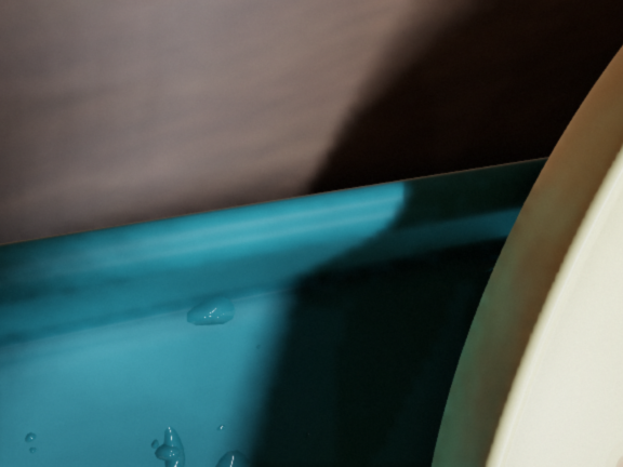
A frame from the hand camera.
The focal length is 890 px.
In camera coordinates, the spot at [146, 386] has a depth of 0.099 m.
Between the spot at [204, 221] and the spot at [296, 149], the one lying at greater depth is the spot at [296, 149].
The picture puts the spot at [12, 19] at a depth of 0.093 m.
